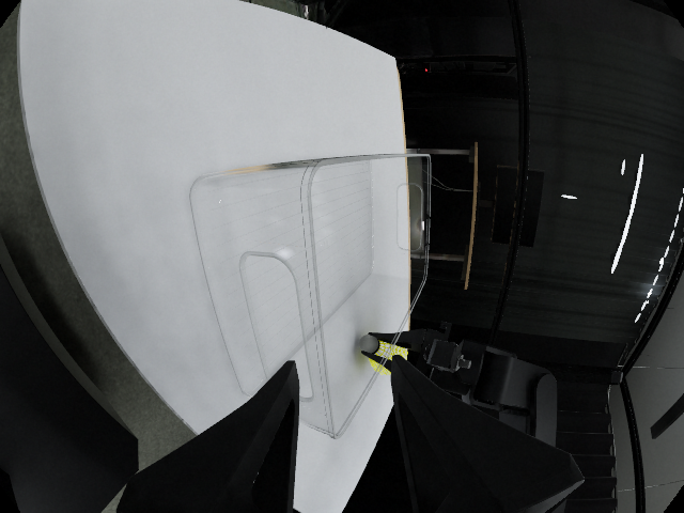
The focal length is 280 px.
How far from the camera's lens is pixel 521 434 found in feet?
0.134

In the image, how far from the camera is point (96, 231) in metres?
0.086

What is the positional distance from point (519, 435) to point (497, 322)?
60.07 inches

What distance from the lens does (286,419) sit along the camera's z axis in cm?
8.6

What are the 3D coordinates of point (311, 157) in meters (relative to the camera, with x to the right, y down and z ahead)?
(-0.025, -0.081, 0.223)

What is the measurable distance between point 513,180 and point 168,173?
1.852 m

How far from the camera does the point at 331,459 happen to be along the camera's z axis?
346mm

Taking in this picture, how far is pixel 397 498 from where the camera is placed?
1.090 meters

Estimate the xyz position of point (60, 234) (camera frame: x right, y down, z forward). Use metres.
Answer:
(-0.109, -0.008, 0.070)

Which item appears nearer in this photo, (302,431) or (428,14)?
(302,431)

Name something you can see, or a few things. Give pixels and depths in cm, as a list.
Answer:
- clear plastic bin (324, 268): 25.7 cm

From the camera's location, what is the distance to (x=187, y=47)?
10.3cm

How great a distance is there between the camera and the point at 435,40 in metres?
1.103

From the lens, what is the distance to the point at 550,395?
253 millimetres

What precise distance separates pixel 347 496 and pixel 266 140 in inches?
26.45

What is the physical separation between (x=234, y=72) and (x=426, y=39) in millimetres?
1500

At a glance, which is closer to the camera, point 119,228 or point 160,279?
point 119,228

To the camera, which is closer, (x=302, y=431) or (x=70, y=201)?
(x=70, y=201)
